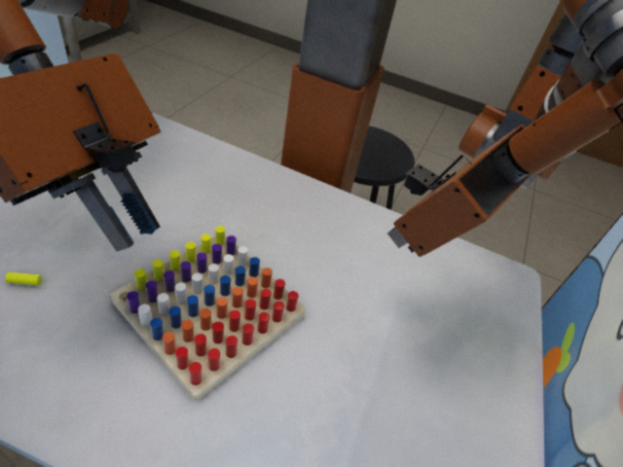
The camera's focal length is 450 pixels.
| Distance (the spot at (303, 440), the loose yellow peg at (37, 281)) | 41 cm |
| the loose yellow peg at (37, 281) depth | 60 cm |
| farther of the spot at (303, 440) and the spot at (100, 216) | The spot at (303, 440) |
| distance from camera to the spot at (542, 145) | 37 cm |
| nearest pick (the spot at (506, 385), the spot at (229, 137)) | The spot at (506, 385) |
